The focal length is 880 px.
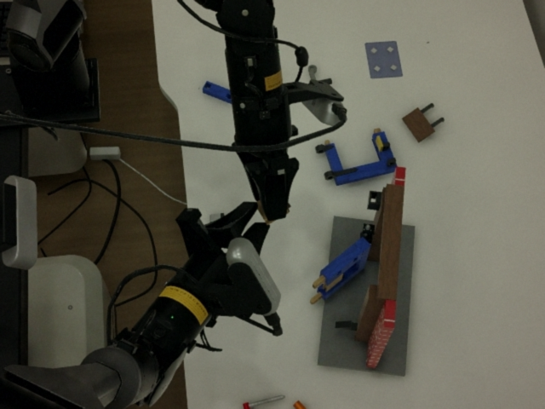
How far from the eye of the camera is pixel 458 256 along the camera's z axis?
4.061ft

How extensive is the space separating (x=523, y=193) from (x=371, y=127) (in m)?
0.242

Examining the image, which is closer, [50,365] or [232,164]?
[232,164]

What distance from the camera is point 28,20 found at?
3.419 ft

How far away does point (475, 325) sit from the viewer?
3.920 feet

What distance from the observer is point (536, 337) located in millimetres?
1189

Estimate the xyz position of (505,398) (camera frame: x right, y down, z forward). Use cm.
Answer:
(30.5, 25.4, 115.3)

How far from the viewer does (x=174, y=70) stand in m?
1.363

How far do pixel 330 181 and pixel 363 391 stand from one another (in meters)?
0.311

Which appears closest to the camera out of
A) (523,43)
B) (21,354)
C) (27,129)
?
(21,354)

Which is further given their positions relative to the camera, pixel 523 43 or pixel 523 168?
pixel 523 43

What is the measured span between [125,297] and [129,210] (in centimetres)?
21.5

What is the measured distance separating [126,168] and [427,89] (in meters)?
0.965

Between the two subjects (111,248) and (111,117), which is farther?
(111,117)

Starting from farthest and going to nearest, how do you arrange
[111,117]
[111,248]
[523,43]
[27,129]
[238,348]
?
[111,117], [111,248], [523,43], [27,129], [238,348]

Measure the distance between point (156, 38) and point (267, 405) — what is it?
0.603 metres

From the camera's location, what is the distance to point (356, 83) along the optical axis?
1359mm

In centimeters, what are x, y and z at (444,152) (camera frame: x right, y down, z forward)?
(25.5, -7.7, 130.9)

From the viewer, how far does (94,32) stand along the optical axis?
2284mm

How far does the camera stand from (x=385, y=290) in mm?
1017

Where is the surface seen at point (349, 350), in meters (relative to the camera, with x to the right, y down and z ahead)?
(0.102, 0.194, 1.166)

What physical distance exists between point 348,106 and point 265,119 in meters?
0.439

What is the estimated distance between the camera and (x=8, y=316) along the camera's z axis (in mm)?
1093
